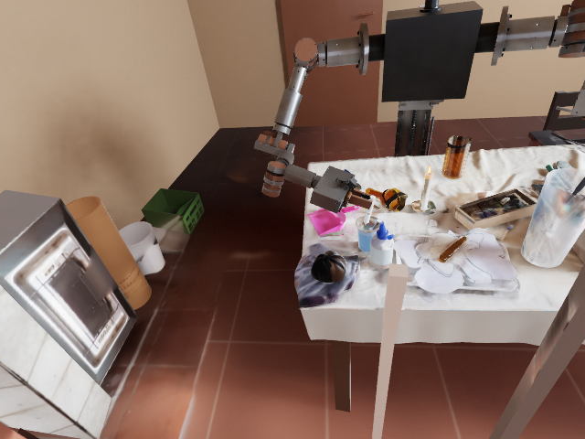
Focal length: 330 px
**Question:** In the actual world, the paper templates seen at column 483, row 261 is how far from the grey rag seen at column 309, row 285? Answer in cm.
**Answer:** It's about 48.2 centimeters.

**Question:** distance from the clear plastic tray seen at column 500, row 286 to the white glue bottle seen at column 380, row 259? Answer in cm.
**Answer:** Around 30.1 centimeters.

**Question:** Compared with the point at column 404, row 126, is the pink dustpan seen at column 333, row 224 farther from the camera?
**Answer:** no

